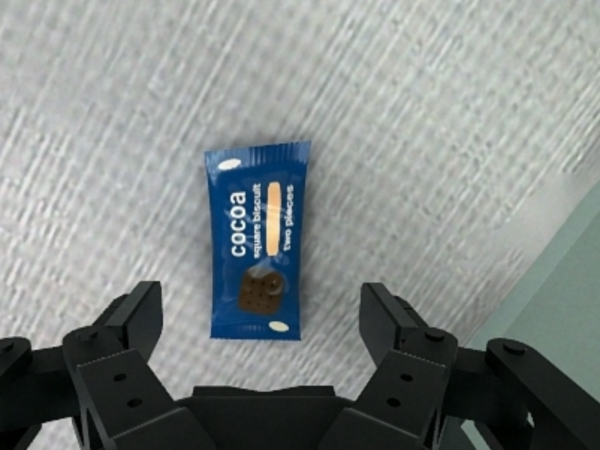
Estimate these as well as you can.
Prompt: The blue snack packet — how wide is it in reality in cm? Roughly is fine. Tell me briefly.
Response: A grasp on the blue snack packet requires a jaw opening of about 5 centimetres.

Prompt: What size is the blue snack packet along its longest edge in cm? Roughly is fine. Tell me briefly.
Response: The span of the blue snack packet along its longest direction is 11 centimetres.

